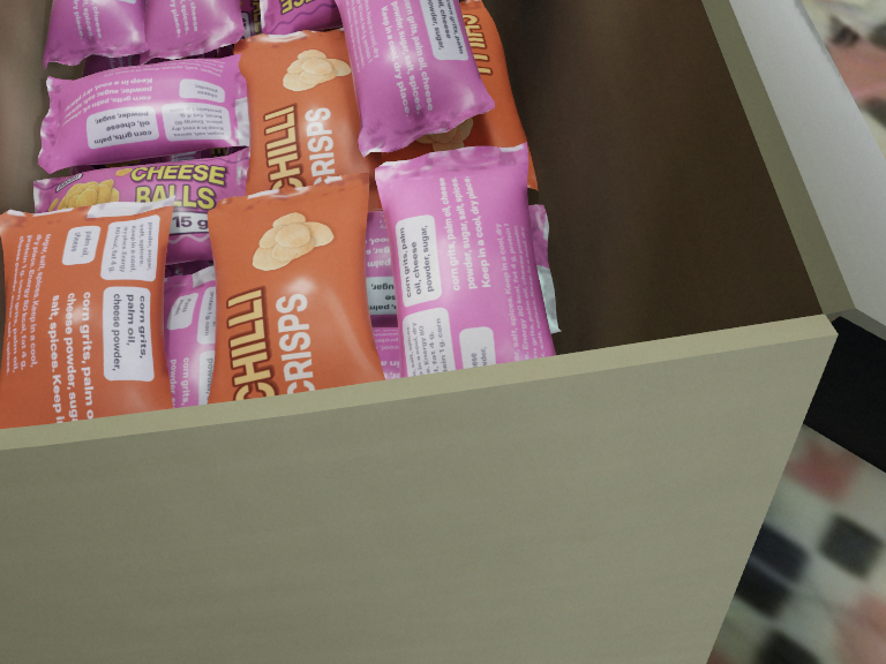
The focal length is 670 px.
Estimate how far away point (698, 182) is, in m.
0.170
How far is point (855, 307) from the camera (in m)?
0.123
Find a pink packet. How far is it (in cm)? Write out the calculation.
Position in the image: (436, 274)
Opposite edges: (392, 268), (533, 248)
Size in the image = √((533 − 392)² + (268 − 248)²) = 142 px
True size ≈ 6.4 cm
Distance = focal length × true size ÷ size in the image = 670 × 6.4 ÷ 142 = 30.2 cm
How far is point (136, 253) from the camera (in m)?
0.337
